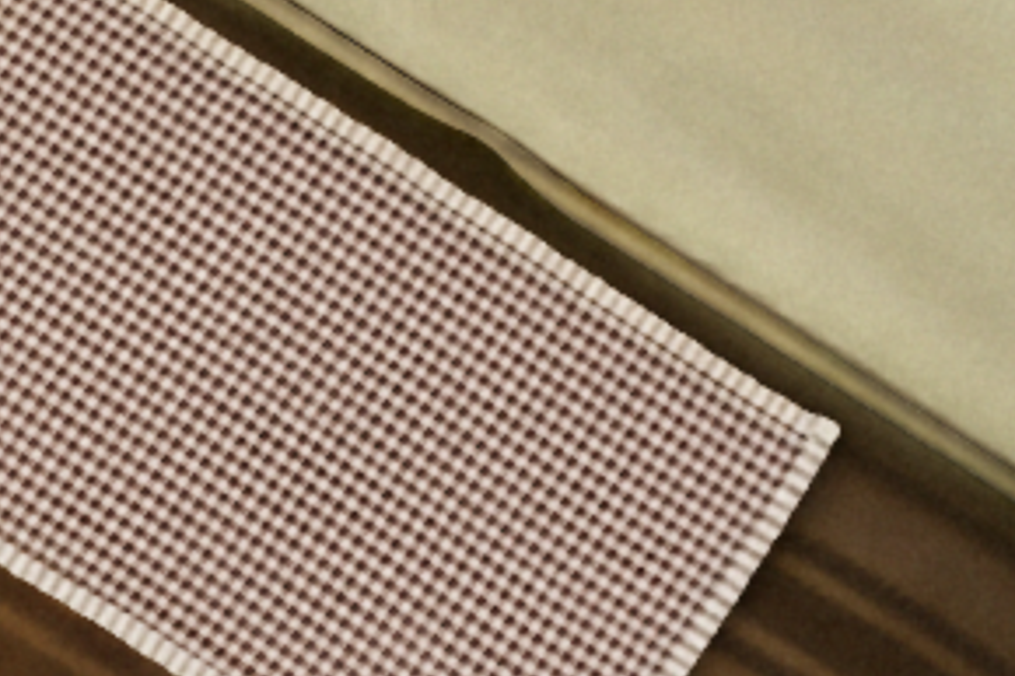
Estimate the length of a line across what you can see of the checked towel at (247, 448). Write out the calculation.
True size ≈ 29.9 cm
Opposite edges: (124, 640), (427, 168)
Size in pixels = √((427 − 124)² + (640 − 168)²) = 561 px
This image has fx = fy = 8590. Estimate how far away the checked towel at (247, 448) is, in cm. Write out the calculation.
Depth = focal length × true size / size in pixels = 8590 × 29.9 / 561 = 457.8 cm
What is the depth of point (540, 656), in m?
4.473
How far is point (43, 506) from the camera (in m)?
4.481
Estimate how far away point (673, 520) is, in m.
4.492
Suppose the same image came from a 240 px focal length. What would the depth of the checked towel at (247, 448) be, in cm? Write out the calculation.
Depth = focal length × true size / size in pixels = 240 × 29.9 / 561 = 12.8 cm
